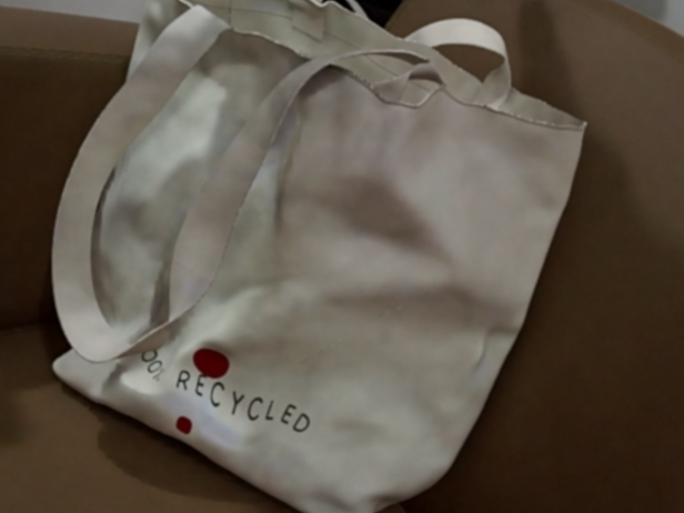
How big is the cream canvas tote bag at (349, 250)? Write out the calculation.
Actual span ≈ 32.9 cm
Opposite edges: (85, 138), (522, 323)
Apparent span = √((522 - 85)² + (323 - 138)²) = 475 px
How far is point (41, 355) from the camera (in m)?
0.616
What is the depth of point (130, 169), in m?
0.571
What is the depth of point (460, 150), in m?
0.499
